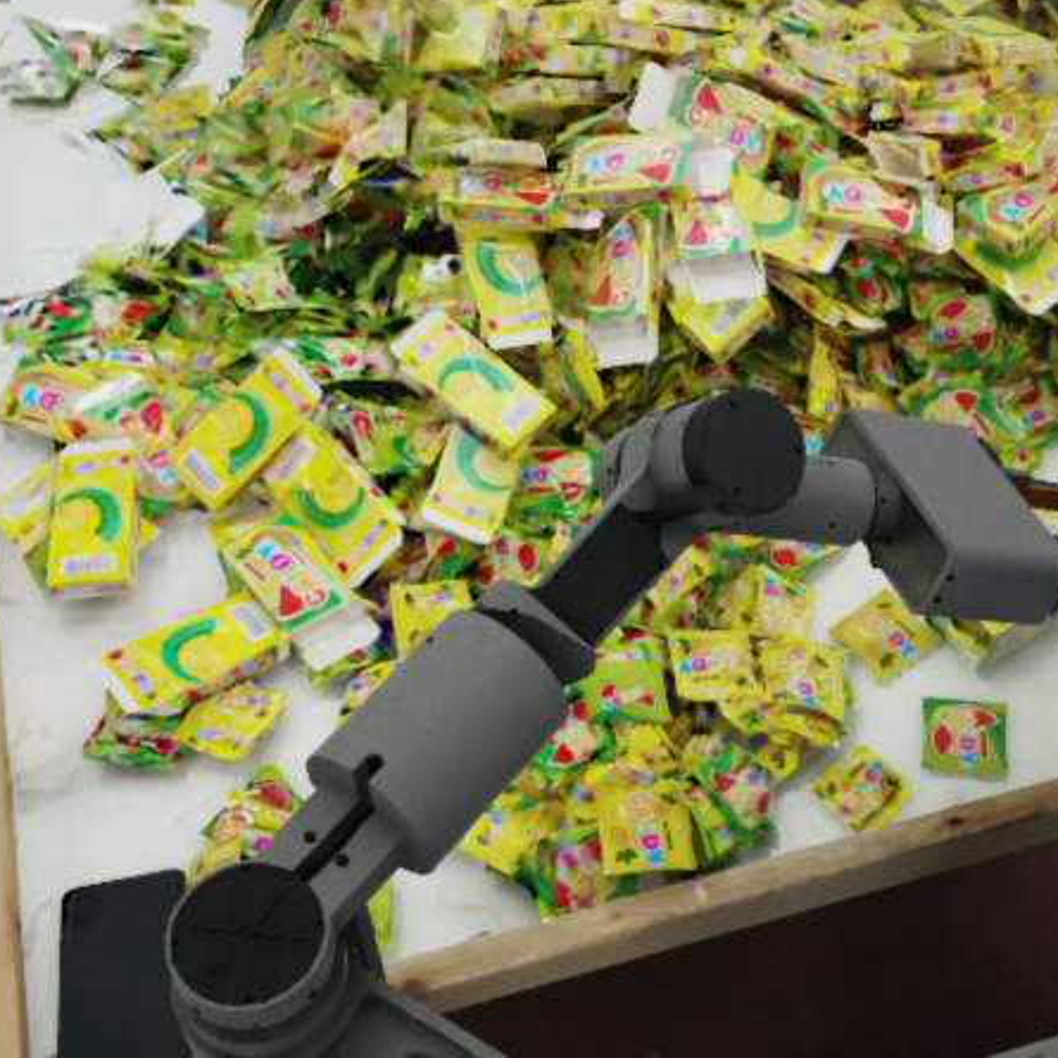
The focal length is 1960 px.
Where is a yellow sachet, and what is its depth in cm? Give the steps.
Location: (659, 828)
Edge pixels: (599, 830), (689, 824)
Size in pixels = √((689 − 599)² + (830 − 824)²) = 90 px
Physical size ≈ 5.8 cm
Depth = focal length × physical size ÷ size in pixels = 1960 × 5.8 ÷ 90 = 126.3 cm
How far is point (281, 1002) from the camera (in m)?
0.772
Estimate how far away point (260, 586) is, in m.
1.378
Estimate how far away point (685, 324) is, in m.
1.433
